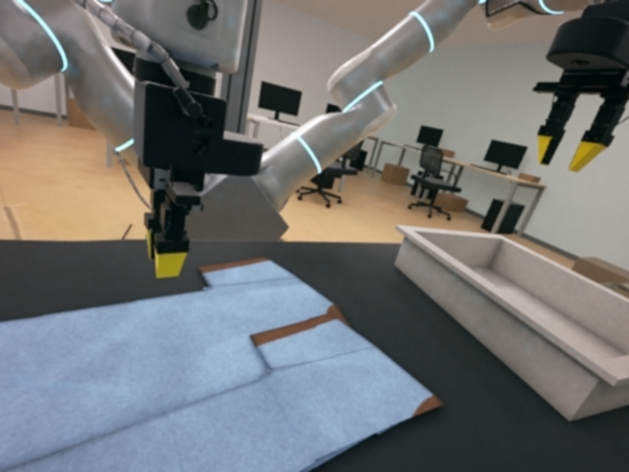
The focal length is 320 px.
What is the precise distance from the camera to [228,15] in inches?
9.48

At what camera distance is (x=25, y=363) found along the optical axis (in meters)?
0.245

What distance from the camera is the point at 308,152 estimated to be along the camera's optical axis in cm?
78.8

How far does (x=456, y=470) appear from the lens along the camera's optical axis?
24.8 centimetres

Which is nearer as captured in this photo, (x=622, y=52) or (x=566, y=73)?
(x=622, y=52)

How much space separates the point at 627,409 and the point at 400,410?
29.8 centimetres

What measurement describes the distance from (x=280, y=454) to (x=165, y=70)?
27.8 cm

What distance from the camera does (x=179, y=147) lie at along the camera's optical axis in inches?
10.49

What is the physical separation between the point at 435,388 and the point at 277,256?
0.973 ft

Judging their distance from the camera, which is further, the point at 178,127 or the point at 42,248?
the point at 42,248

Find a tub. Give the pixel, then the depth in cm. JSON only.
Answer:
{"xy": [547, 336], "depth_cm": 33.5}

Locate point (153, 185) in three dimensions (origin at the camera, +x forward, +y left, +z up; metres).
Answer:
(0.271, 0.137, 0.043)

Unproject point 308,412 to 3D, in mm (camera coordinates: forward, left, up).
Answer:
(256, 5, -142)

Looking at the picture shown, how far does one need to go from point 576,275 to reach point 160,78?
2.171 ft

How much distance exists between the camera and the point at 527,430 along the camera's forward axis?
301 mm

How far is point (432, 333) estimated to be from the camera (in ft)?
1.366

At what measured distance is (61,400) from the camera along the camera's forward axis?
0.739 feet
